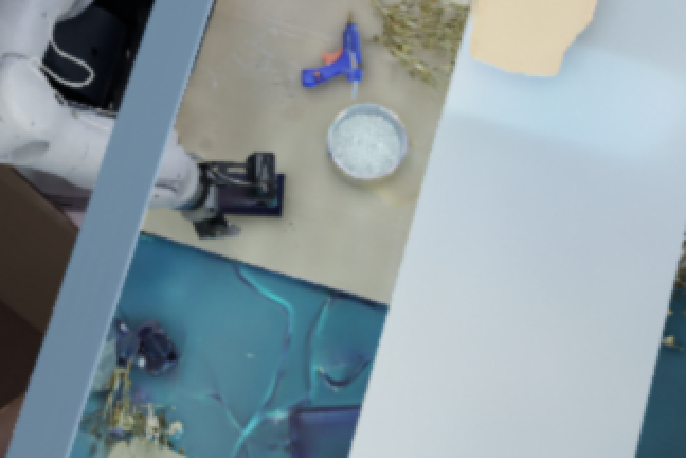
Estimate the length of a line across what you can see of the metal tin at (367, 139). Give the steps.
Physical span ≈ 12.9 cm
Edge pixels: (367, 103), (367, 183)
Apparent span = 183 - 103 = 80 px
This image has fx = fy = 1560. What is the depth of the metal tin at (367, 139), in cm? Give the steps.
Distance = focal length · physical span / apparent span = 1560 · 12.9 / 80 = 251.6 cm
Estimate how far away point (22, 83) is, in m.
1.807
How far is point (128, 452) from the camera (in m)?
2.395
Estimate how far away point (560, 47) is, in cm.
204.2
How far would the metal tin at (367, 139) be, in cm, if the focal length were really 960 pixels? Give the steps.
Distance = focal length · physical span / apparent span = 960 · 12.9 / 80 = 154.8 cm
